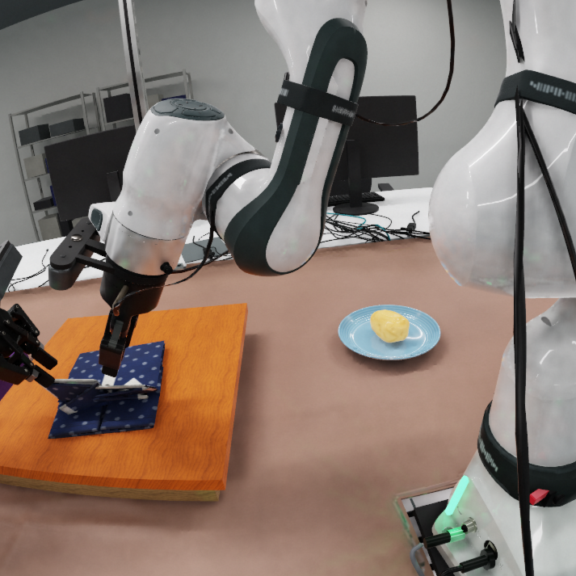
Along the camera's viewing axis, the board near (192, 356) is 66.9 centimeters out.
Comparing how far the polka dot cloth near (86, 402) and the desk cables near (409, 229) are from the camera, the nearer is the polka dot cloth.
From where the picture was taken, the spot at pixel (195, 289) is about 109.6 centimeters away.
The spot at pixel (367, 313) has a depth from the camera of 85.2 centimeters.
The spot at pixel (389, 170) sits 166.8 centimeters from the camera.
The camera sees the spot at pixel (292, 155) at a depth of 33.5 centimeters.
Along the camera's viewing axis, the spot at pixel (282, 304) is 96.8 centimeters out.
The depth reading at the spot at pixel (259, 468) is 52.7 centimeters.
